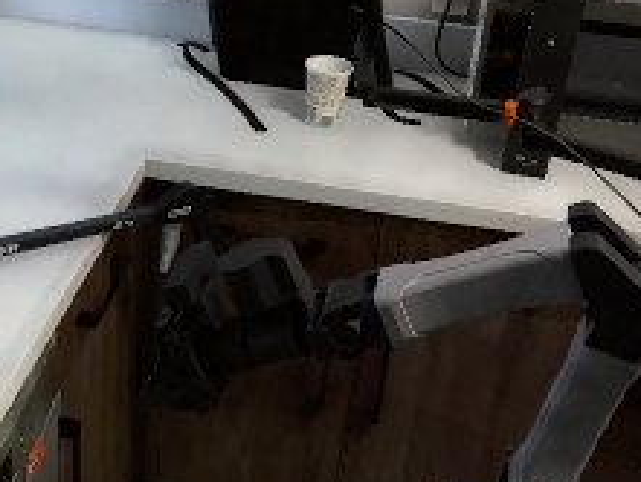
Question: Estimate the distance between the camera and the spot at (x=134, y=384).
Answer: 2.40 m

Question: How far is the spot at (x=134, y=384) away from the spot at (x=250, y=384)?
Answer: 0.23 m

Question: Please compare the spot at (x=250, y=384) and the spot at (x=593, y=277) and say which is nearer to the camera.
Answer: the spot at (x=593, y=277)

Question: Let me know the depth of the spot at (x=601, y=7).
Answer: 2.17 m

